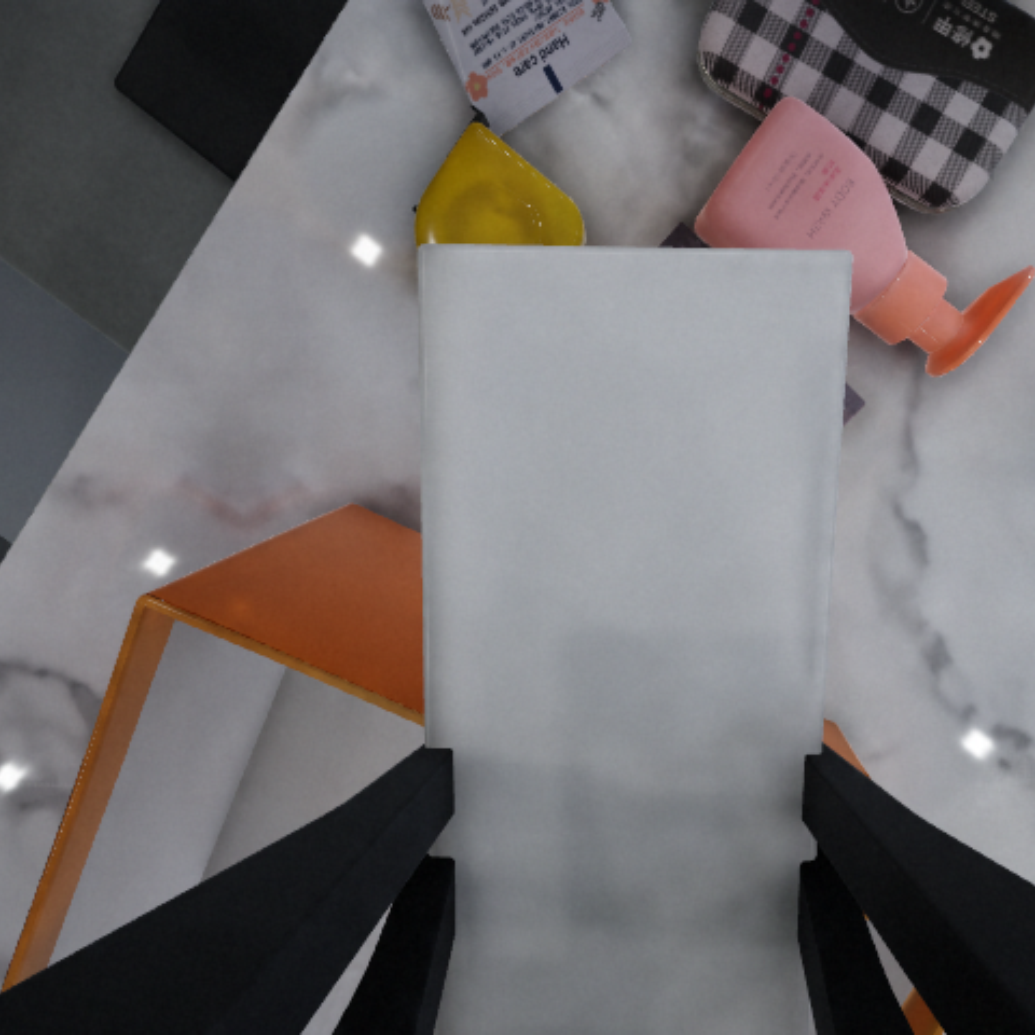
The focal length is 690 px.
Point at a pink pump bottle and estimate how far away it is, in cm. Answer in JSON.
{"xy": [801, 156], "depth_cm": 19.4}
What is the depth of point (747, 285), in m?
0.087
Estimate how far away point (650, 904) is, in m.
0.098
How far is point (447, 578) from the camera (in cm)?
9.2
